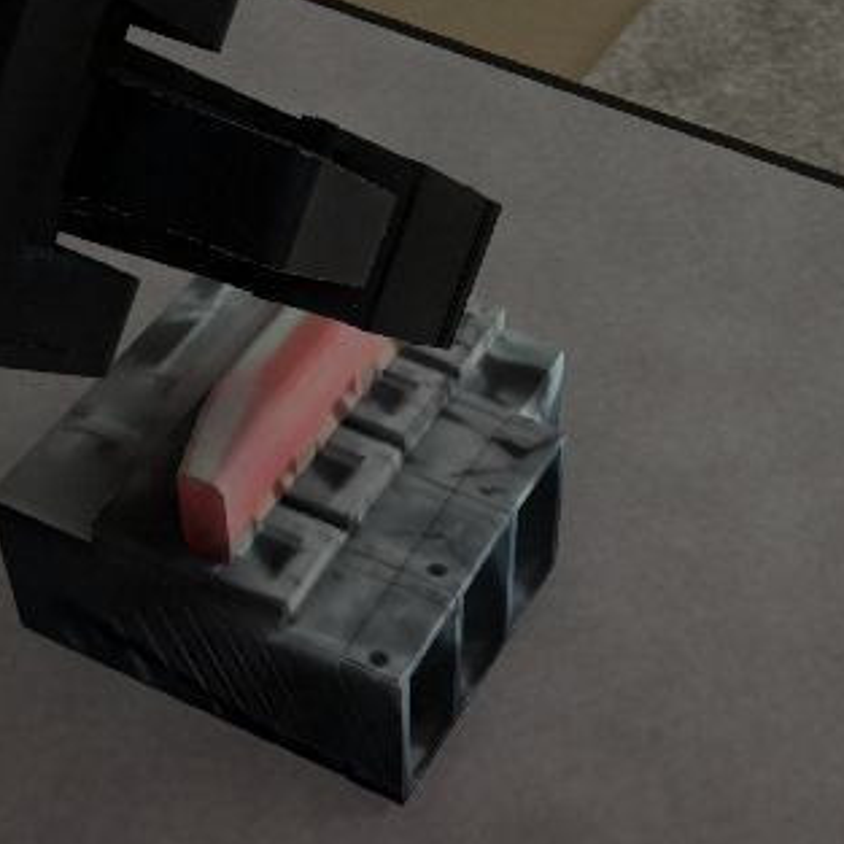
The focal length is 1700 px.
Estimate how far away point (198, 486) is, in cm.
32.7
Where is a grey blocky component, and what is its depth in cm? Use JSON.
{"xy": [351, 597], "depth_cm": 34.6}
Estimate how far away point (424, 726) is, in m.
0.378
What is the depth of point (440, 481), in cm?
36.8
